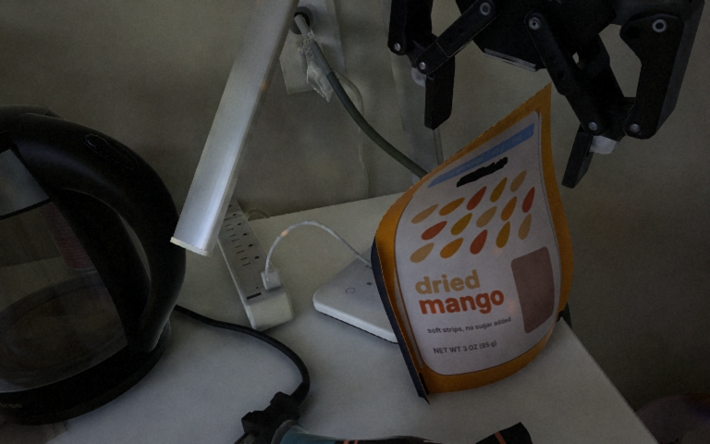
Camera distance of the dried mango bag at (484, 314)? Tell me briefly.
The depth is 36.4 cm.
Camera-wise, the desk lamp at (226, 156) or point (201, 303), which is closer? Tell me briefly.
The desk lamp at (226, 156) is closest.
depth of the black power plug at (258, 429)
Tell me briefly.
About 34.1 cm.
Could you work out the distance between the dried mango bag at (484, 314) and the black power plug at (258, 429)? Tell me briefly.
About 17.0 cm, straight-line.
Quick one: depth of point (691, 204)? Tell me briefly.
Approximately 74.7 cm.
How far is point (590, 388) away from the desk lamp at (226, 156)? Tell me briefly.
They're about 28.5 cm apart.
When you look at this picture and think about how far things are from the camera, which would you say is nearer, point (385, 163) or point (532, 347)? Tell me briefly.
Point (532, 347), it seems.
